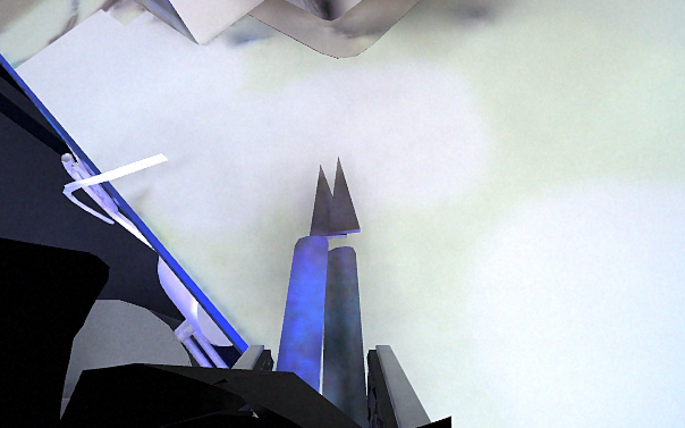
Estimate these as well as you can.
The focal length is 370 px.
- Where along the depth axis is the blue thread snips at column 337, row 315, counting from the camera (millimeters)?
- ~112 mm
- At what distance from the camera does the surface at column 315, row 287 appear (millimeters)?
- ~118 mm
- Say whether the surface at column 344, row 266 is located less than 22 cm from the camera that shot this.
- Yep
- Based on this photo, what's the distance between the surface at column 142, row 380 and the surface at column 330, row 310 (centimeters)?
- ~10.1 cm
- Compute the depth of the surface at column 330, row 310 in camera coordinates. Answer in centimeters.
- ~11.3 cm
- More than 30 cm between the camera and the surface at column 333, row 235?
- Nope
